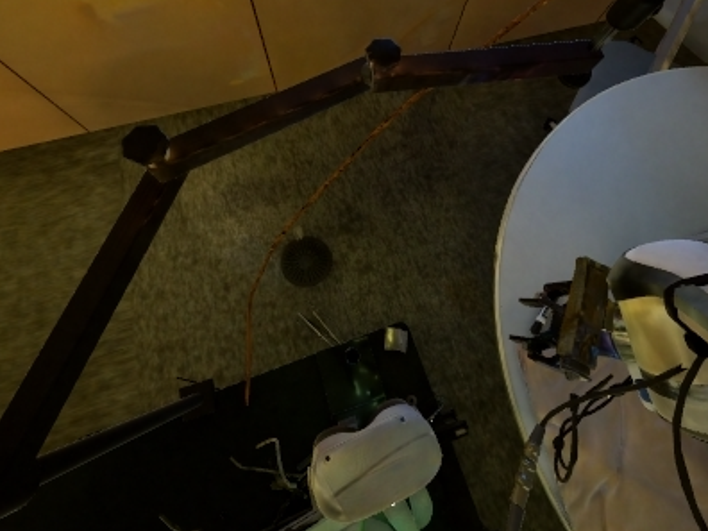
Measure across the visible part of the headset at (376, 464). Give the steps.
Real span ≈ 15.5 cm
Edges: (313, 453), (435, 475)
Apparent span = √((435 - 313)² + (475 - 453)²) = 124 px
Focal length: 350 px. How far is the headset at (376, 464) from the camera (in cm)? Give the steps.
Distance from the camera = focal length · real span / apparent span = 350 · 15.5 / 124 = 43.8 cm
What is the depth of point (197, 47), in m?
1.366
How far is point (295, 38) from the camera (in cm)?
145.7
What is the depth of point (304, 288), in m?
1.420
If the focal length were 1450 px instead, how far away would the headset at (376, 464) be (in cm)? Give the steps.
Distance from the camera = focal length · real span / apparent span = 1450 · 15.5 / 124 = 181.2 cm
